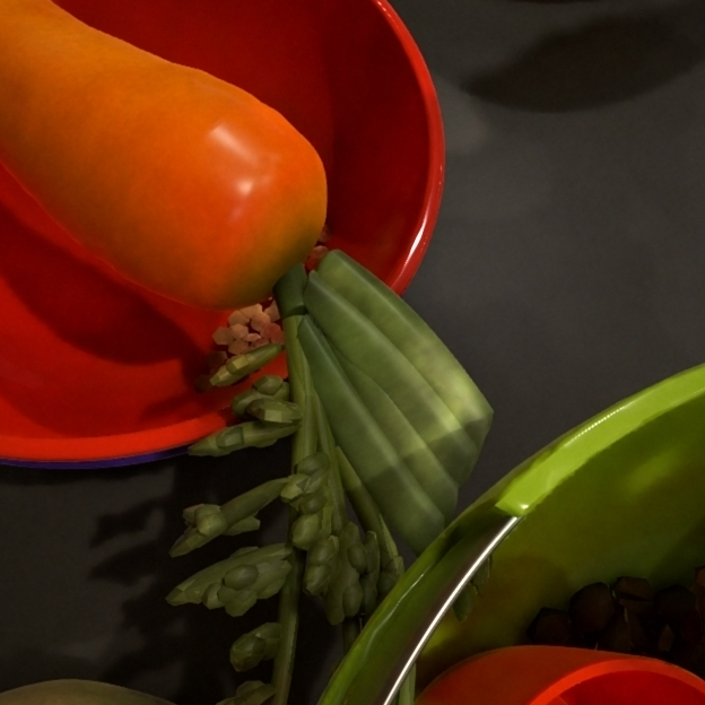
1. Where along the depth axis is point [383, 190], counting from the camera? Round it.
16 cm.
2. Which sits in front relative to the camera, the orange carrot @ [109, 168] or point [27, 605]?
The orange carrot @ [109, 168].
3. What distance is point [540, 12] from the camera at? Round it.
24 cm.
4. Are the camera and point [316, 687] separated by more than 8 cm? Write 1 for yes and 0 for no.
1
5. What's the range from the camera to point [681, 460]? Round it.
13 cm.
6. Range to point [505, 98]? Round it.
22 cm.
